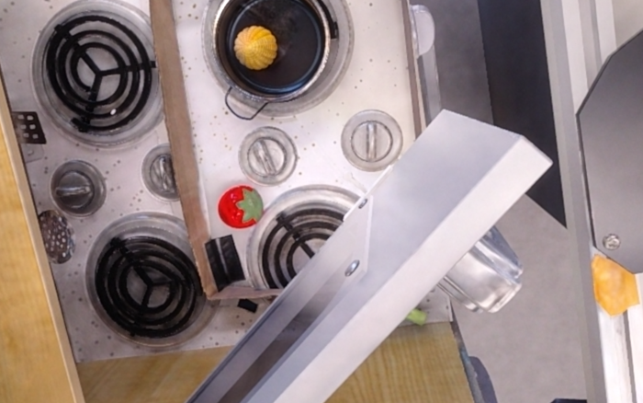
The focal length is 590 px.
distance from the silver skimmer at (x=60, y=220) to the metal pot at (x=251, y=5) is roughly 24.5 cm
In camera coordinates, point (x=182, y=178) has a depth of 51.3 cm.
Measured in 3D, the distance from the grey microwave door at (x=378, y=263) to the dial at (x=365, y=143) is 37.1 cm.
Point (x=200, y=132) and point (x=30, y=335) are 25.8 cm apart.
